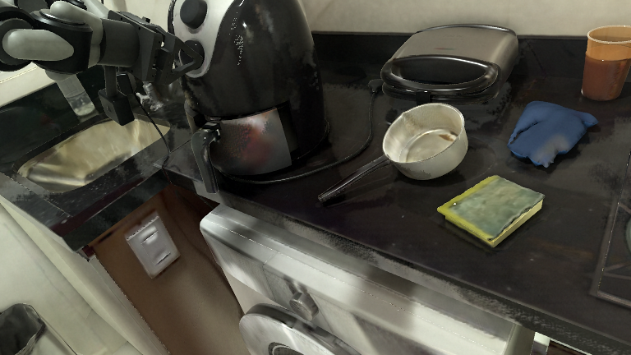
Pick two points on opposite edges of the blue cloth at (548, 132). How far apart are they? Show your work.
Real size: about 9.6 cm
Edge pixels: (518, 119), (574, 144)
Size in the image = sqrt((574 - 518)^2 + (144 - 119)^2) = 61 px
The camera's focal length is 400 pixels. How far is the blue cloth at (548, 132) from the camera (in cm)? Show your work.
Depth = focal length * real size / size in the image = 400 * 9.6 / 61 = 63.0 cm
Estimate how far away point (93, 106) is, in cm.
125.1
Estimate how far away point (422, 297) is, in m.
0.58
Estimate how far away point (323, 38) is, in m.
1.11
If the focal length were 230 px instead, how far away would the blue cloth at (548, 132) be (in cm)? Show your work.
Depth = focal length * real size / size in the image = 230 * 9.6 / 61 = 36.2 cm
